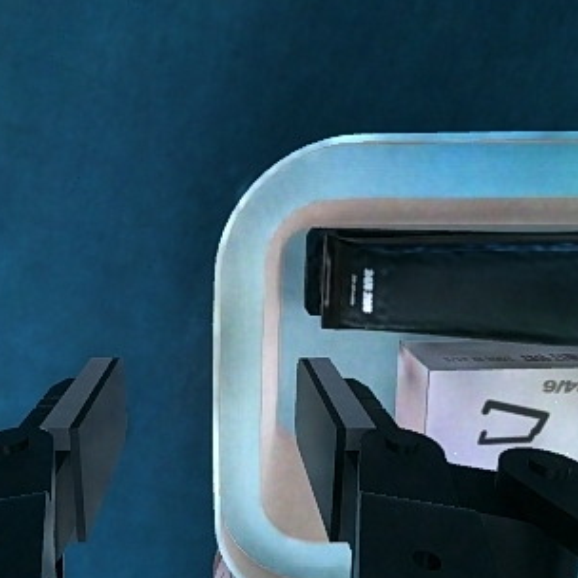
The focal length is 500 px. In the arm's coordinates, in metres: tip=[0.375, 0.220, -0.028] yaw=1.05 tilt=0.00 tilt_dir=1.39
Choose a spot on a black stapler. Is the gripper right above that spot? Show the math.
Black stapler: at (548, 289)
Going straight down, the gripper lands at: (212, 320)
Offset right in the image ≈ 0.088 m
Offset up in the image ≈ 0.023 m
Image right, in the arm's axes = (cos(yaw), sin(yaw)) = (cos(1.05), sin(1.05)) = (0.498, 0.867)
Image up, in the arm's axes = (-sin(yaw), cos(yaw)) = (-0.867, 0.498)
Move = offset right × image right + offset up × image up = 0.088 × (0.498, 0.867) + 0.023 × (-0.867, 0.498) = (0.024, 0.088) m
Goal = tip + move = (0.375, 0.220) + (0.024, 0.088) = (0.399, 0.308) m
Length of the move = √(0.024² + 0.088²) = 0.091 m
Lined up (within 0.02 m)? 0.091 ≥ 0.02, so no
